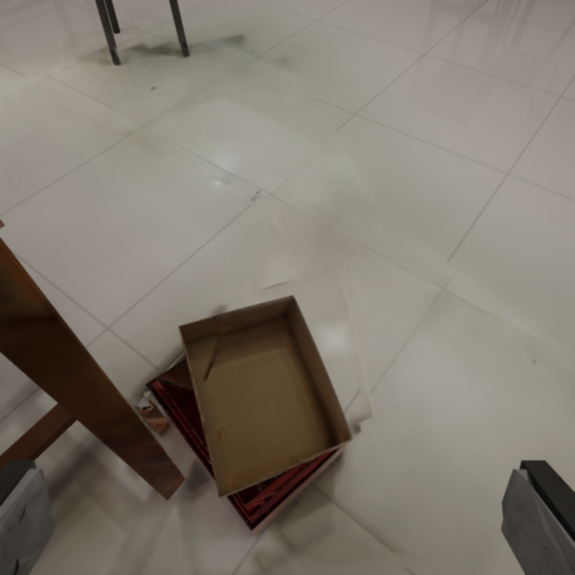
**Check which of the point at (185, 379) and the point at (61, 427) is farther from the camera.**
The point at (185, 379).

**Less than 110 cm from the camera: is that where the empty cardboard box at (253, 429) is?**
Yes.

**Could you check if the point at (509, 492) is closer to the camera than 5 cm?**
No.

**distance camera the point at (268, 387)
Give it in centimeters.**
85.7 cm.

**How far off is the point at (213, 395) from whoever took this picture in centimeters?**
83.2 cm.

